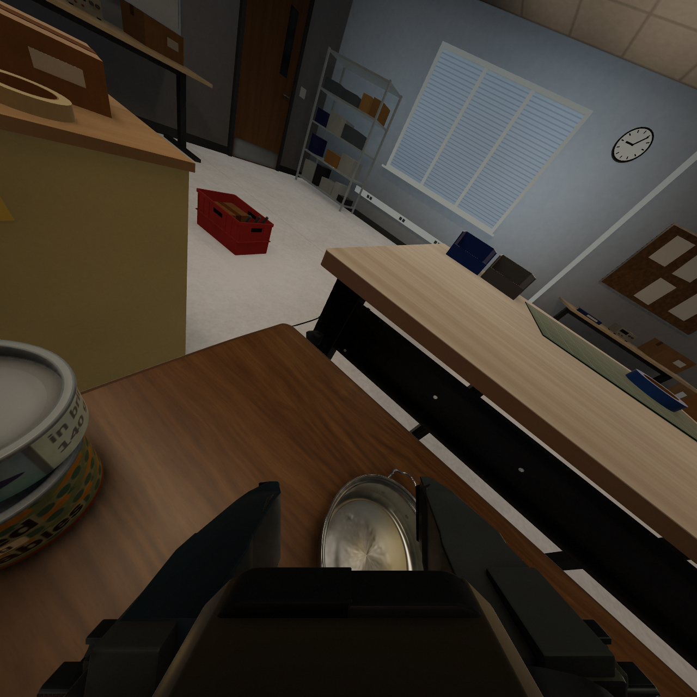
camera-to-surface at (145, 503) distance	14.6 centimeters.
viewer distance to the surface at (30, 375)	10.3 centimeters.
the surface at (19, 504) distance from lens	9.2 centimeters.
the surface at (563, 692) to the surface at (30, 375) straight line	18.8 centimeters.
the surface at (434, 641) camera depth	1.8 centimeters.
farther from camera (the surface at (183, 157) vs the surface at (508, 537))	The surface at (183, 157).
